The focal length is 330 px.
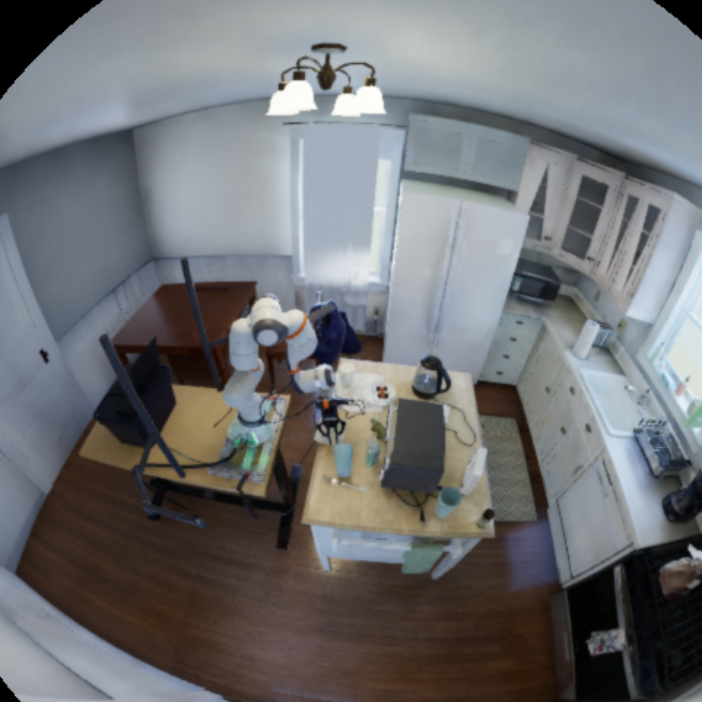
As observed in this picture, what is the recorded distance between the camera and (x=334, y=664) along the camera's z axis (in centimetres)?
123.7

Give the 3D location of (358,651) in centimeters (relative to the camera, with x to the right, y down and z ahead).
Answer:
(0.0, 170.3, 130.7)

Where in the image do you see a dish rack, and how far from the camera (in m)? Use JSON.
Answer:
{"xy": [645, 445], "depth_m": 1.299}

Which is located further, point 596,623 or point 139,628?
point 139,628

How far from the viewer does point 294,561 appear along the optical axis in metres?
1.770

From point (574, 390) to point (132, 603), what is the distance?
343.4cm

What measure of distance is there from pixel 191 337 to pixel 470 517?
2.262m

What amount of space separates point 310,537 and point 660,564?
2.089m

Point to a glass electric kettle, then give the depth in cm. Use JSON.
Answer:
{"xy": [426, 380], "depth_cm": 161.7}

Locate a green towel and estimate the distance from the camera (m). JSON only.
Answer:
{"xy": [425, 552], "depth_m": 1.136}

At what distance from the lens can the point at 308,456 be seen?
2434 millimetres

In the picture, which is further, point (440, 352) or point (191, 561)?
point (440, 352)

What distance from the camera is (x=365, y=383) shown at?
1785mm

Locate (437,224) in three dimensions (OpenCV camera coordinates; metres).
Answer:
(0.591, -0.913, 2.160)

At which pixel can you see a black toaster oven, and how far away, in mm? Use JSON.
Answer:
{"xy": [415, 450], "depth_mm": 1200}

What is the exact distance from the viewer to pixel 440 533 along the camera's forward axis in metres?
1.113

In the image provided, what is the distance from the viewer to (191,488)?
2071 mm

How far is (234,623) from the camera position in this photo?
1.397m

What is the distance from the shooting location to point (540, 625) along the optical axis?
1.310 m

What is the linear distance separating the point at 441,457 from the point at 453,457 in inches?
10.90

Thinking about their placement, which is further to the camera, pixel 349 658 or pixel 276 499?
pixel 276 499
